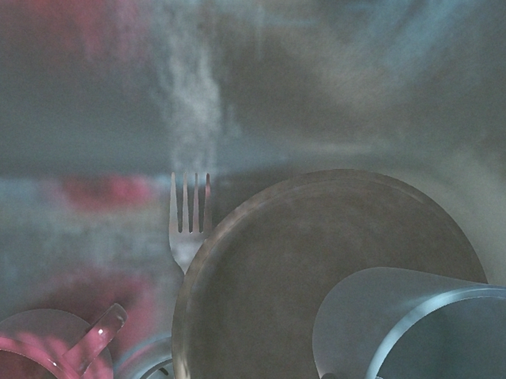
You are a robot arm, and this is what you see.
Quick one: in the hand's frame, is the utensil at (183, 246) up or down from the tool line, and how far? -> up: 4.7 cm
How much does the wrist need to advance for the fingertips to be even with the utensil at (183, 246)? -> approximately 9.6 cm
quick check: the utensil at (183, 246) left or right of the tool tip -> left
